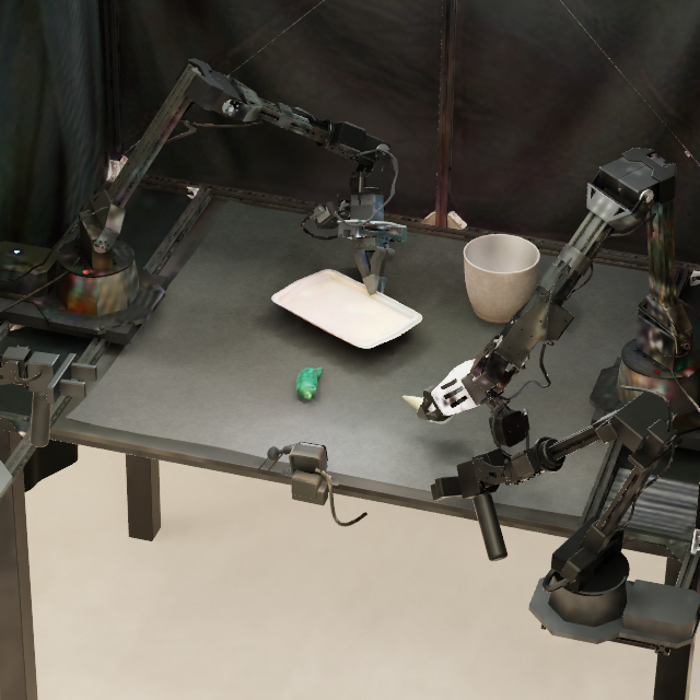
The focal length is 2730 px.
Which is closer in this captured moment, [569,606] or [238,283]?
[569,606]

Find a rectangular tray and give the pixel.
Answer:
[336, 294]

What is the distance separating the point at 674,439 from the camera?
142.98 inches

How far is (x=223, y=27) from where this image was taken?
15.304 feet

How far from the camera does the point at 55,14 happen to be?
4.481 m

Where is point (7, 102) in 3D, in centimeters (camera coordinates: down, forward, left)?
(-40.7, 449.3, 56.4)

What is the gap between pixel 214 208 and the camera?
4781 mm

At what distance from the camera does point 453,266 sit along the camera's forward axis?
15.184 feet

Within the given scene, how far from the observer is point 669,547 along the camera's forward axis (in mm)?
3978

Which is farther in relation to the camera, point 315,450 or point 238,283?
point 238,283

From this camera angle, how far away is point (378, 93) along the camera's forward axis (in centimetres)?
466.8

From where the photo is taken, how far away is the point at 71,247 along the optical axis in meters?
4.442

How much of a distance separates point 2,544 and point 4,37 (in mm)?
829

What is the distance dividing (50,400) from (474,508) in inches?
25.86

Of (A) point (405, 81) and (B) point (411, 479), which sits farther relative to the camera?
(A) point (405, 81)

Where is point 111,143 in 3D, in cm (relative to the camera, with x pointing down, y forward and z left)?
(-36.4, 482.8, 42.2)

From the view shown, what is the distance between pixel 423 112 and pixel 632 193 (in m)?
0.802

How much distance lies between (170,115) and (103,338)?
37.9 cm

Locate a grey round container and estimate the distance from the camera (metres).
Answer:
(490, 281), 4.414 metres
